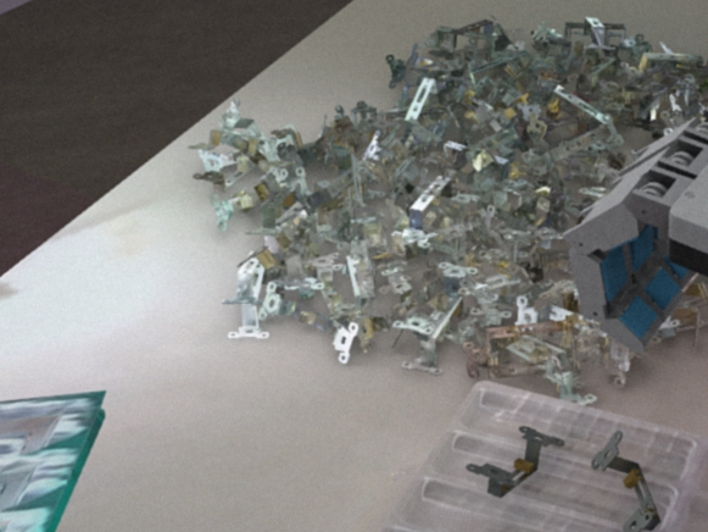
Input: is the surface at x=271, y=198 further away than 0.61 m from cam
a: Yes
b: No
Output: a
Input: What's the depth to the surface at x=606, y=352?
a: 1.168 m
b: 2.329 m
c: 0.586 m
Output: a
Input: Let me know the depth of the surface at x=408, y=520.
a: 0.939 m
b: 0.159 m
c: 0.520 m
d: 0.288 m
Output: a
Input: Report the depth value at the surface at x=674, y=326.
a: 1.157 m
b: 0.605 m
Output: a
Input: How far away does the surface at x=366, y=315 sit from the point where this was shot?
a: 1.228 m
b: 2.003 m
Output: a
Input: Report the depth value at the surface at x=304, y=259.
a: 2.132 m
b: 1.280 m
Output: b
